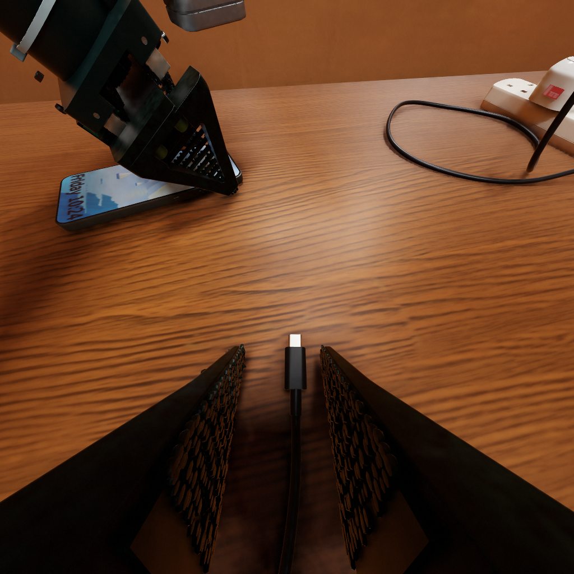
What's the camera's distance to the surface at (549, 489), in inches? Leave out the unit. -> 3.4
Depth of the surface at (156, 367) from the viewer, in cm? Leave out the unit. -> 10.9
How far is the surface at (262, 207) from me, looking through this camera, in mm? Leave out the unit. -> 176
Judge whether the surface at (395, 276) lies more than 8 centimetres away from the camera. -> yes
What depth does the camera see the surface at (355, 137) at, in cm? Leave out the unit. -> 24.1
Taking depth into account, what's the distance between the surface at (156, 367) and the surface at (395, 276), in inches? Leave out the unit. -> 6.5
